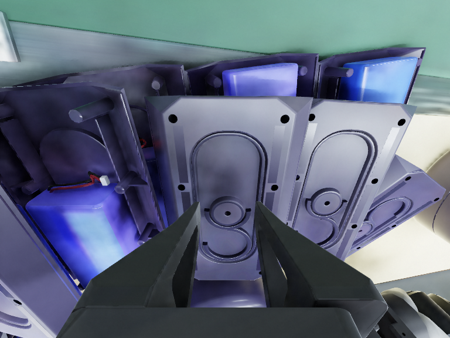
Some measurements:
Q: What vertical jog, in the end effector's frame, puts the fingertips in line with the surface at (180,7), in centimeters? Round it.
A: Move the gripper 12 cm up.
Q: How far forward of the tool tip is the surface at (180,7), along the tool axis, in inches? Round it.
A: Roughly 3 in.
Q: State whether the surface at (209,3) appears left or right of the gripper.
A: Hmm, left.
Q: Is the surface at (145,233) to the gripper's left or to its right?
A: From what I can see, left.
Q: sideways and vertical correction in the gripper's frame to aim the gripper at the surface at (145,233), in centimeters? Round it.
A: It's 6 cm left and 3 cm down.
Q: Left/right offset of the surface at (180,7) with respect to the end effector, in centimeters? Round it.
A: Should be 3 cm left.
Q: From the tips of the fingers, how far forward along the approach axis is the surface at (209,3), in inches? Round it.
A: Roughly 3 in.
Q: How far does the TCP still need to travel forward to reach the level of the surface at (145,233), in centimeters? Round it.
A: Looks like 1 cm.
